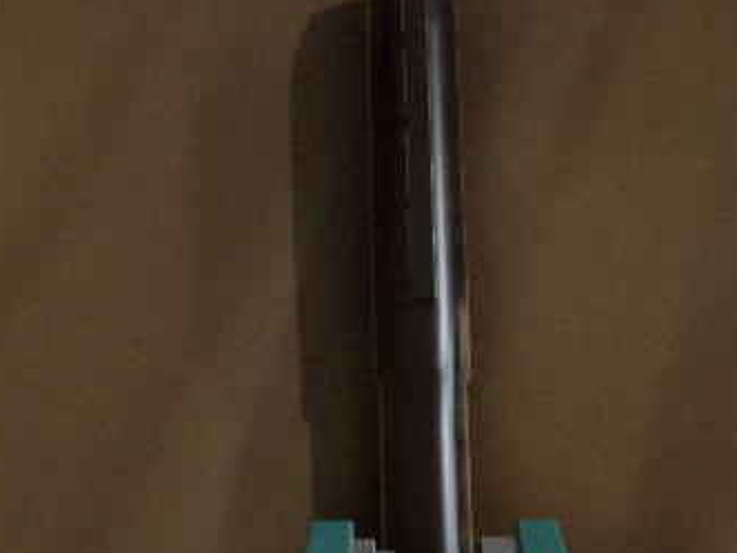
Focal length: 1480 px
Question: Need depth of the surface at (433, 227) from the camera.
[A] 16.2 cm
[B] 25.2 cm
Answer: A

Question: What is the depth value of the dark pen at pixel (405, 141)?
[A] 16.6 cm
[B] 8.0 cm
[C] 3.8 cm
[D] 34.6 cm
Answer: A

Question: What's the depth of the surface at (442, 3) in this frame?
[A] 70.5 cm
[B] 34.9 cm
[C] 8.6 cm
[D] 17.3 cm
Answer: D

